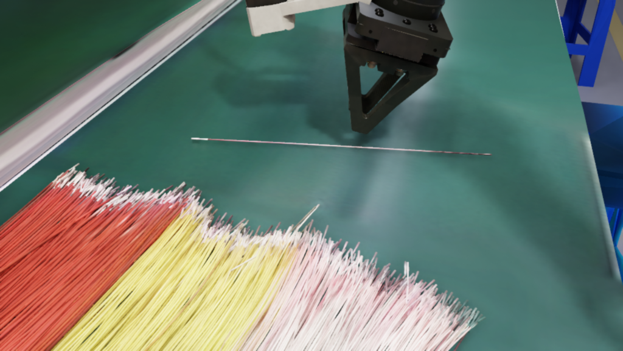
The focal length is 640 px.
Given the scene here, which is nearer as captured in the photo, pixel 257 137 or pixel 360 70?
pixel 257 137

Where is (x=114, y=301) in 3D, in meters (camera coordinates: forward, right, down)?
(0.340, -0.105, 0.067)

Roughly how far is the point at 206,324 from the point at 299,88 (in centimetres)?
32.5

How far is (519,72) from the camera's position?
687 millimetres

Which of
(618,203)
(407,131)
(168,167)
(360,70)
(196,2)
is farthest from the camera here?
(618,203)

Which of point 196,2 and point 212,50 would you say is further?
point 196,2

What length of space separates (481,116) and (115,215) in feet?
1.139

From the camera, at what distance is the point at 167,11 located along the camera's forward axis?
777 mm

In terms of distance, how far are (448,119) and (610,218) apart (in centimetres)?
98.3

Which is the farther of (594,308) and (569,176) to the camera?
(569,176)

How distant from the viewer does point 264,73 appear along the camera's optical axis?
635 millimetres

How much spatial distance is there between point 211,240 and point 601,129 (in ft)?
3.256

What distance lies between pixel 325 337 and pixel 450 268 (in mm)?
108

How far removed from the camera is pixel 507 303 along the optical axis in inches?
14.83

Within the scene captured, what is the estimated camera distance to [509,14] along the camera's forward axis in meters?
0.860

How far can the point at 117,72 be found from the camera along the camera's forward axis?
0.608 metres

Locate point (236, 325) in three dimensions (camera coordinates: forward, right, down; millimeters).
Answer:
(334, -39, 78)

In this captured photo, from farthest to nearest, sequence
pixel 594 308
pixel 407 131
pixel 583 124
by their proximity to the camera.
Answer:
1. pixel 583 124
2. pixel 407 131
3. pixel 594 308

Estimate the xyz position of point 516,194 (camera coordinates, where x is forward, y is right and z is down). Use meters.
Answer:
(0.479, 0.155, 0.014)

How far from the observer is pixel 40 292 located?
34.1 cm

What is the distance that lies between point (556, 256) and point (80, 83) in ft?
1.391

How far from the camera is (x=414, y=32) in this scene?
1.359ft

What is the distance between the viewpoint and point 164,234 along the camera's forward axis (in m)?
0.391
